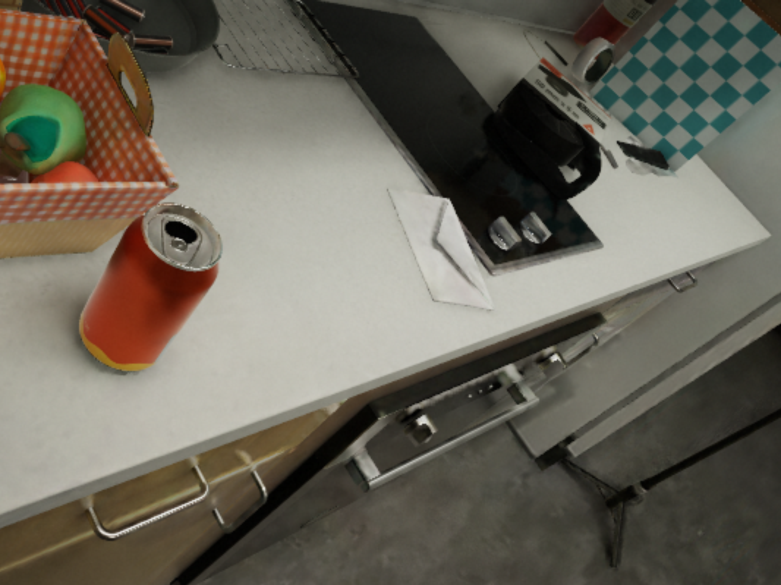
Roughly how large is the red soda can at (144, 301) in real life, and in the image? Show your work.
Physical size ≈ 12.6 cm
Edge pixels: (110, 367), (194, 209)
Size in pixels = √((194 - 110)² + (367 - 209)²) = 179 px
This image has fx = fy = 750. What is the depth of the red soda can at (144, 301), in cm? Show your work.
Depth = focal length · physical size / size in pixels = 750 · 12.6 / 179 = 52.8 cm
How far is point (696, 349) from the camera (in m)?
1.755
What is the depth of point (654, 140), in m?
1.478
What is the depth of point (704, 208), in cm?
144.2
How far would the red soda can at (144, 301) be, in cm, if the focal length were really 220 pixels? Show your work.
Depth = focal length · physical size / size in pixels = 220 · 12.6 / 179 = 15.5 cm
